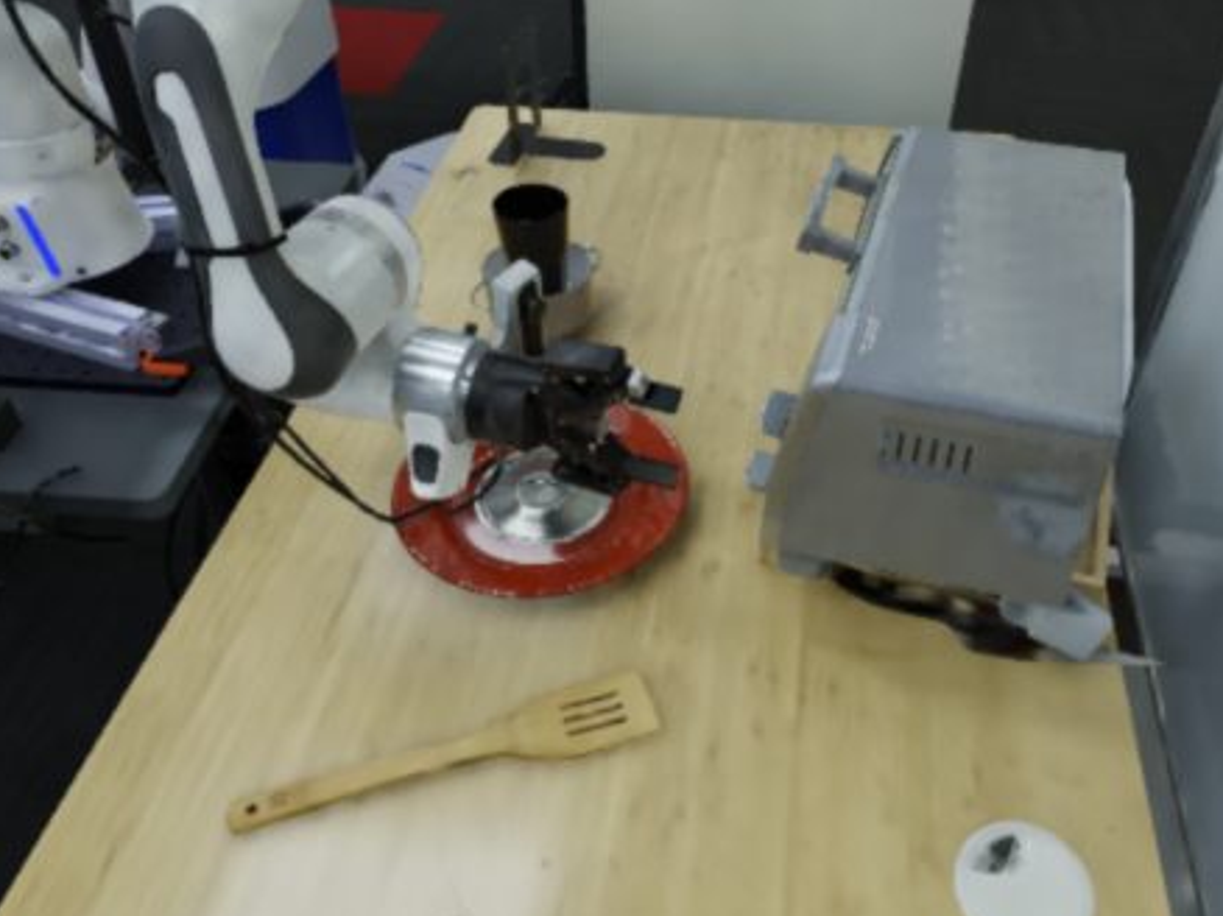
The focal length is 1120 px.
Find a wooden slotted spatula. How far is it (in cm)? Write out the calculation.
Pixel: (543, 738)
Edges: (237, 834), (650, 697)
Apparent span = √((650 − 237)² + (834 − 697)²) = 435 px
True span ≈ 29.5 cm
Depth = focal length × true span ÷ apparent span = 1120 × 29.5 ÷ 435 = 76.0 cm
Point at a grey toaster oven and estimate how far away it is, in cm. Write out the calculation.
Pixel: (1012, 336)
Edges: (807, 368), (1121, 409)
Apparent span = √((1121 − 807)² + (409 − 368)²) = 317 px
True span ≈ 20.1 cm
Depth = focal length × true span ÷ apparent span = 1120 × 20.1 ÷ 317 = 71.0 cm
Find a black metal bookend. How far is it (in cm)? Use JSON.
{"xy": [520, 143], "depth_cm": 145.1}
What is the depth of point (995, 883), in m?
0.729
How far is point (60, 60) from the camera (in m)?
1.004
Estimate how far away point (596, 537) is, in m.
0.951
